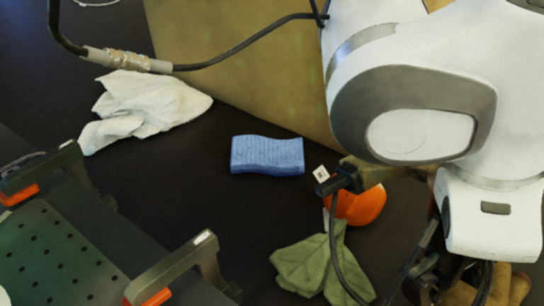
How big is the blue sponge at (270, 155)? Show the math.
True size ≈ 11.0 cm
Edge pixels: (230, 153), (303, 157)
Apparent size = √((303 - 230)² + (157 - 153)²) = 73 px
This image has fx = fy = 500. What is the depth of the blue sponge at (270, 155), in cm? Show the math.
Depth = focal length · true size / apparent size = 500 · 11.0 / 73 = 75.3 cm
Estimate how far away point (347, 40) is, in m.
0.37
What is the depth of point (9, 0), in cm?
127.4
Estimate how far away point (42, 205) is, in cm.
54.4
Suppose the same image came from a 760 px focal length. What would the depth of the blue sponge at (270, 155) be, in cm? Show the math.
Depth = focal length · true size / apparent size = 760 · 11.0 / 73 = 114.5 cm
